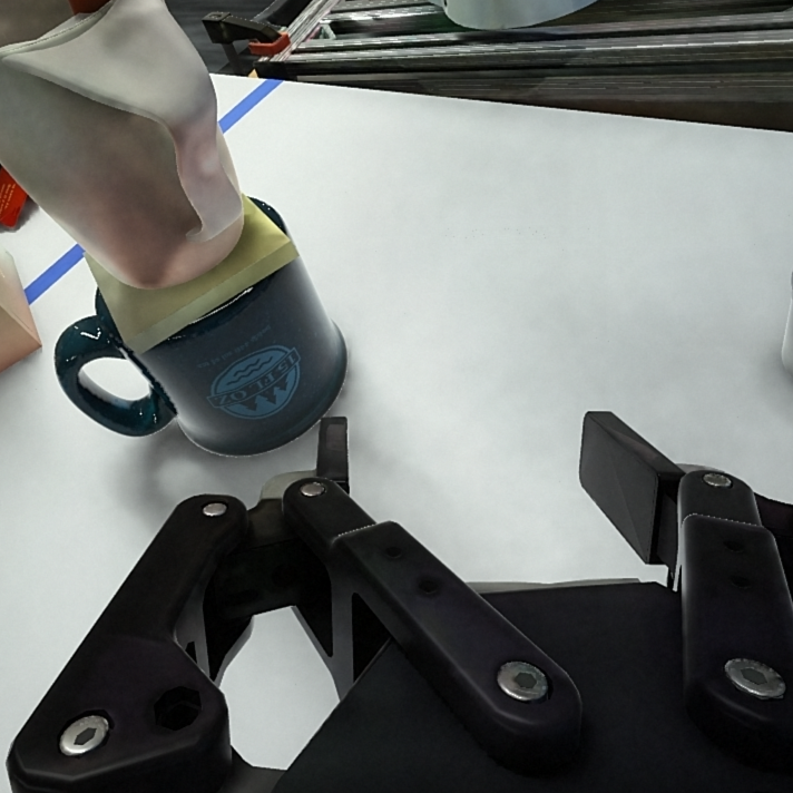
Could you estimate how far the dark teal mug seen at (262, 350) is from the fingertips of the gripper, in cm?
11.6 cm

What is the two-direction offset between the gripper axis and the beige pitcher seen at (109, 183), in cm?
Left 11.2 cm, then up 6.9 cm

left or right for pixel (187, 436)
Left

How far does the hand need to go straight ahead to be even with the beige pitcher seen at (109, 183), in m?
0.052 m

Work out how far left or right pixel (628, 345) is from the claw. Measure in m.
Right 0.104 m

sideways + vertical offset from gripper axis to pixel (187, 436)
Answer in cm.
Left 11.4 cm, then down 6.4 cm

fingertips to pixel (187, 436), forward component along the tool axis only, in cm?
13.9 cm

